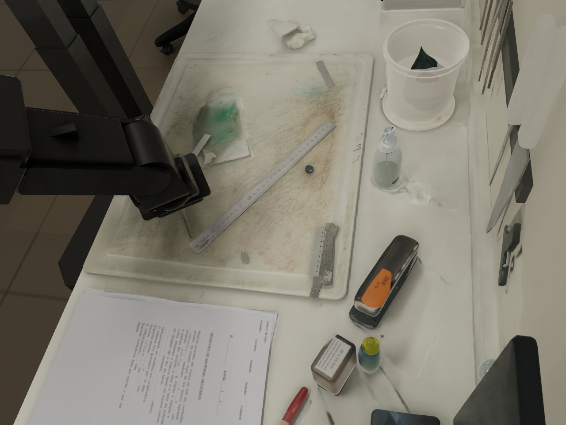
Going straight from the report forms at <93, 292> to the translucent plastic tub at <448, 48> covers 67.6 cm.
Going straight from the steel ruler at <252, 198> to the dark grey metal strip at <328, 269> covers 17.7 cm.
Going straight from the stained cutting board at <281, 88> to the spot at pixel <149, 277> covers 42.3 cm.
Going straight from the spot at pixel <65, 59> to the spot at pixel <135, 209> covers 36.3 cm.
